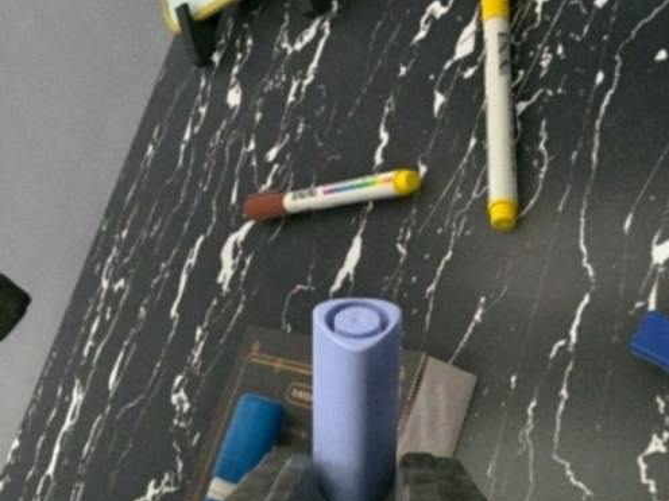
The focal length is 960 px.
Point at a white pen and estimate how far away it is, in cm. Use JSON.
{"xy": [506, 177], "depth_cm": 34.8}
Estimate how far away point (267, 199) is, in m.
0.488
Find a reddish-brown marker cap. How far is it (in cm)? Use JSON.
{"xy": [266, 208], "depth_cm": 48.9}
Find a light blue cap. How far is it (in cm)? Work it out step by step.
Position in the image: (364, 451)
Endpoints: (312, 409), (398, 409)
Apparent span = 398 − 312 = 86 px
Physical span ≈ 1.2 cm
Depth = focal length × physical span / apparent span = 960 × 1.2 / 86 = 13.4 cm
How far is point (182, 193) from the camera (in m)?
0.623
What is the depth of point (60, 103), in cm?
76.1
